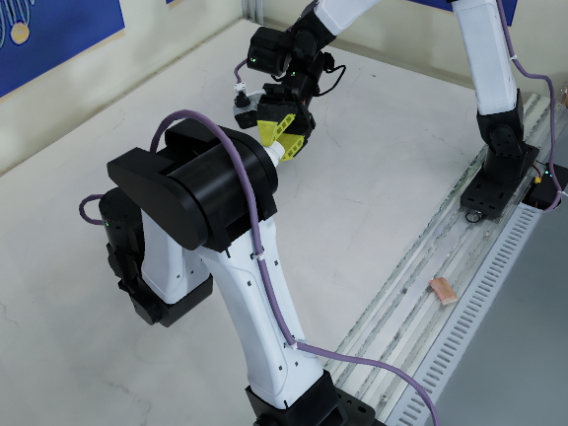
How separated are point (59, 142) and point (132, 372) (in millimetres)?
572

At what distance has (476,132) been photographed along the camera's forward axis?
1.179 metres

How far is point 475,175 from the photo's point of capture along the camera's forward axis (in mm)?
1090

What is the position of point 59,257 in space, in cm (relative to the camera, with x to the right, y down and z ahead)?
(-36.1, 7.2, 98.4)

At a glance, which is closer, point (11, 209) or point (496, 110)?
point (496, 110)

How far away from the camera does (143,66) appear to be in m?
1.356

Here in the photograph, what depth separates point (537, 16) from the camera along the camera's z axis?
1179 mm

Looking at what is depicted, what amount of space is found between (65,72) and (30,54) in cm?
8.8

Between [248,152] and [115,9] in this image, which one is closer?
[248,152]

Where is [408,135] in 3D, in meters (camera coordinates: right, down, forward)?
(0.242, -0.150, 1.180)

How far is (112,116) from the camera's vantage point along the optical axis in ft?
4.146

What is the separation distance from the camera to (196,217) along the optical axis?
46.8 centimetres

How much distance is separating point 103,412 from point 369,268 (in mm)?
432

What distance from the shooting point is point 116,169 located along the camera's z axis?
20.58 inches

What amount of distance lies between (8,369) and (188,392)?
0.256 meters

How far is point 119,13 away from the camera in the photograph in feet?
4.080

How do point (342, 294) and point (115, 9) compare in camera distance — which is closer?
point (342, 294)
